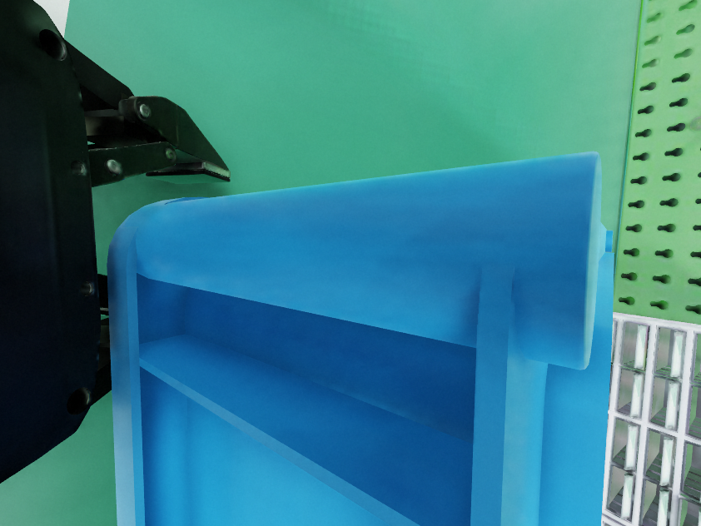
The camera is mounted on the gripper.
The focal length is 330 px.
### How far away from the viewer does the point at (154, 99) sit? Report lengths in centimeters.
About 10.6 centimeters

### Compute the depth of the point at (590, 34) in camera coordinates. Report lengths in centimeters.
About 52.0 centimeters

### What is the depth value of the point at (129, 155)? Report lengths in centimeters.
About 9.5 centimeters

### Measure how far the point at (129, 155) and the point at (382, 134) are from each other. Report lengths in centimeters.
About 19.5 centimeters

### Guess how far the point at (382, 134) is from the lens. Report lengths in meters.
About 0.254 meters

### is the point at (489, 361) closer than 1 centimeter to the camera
No

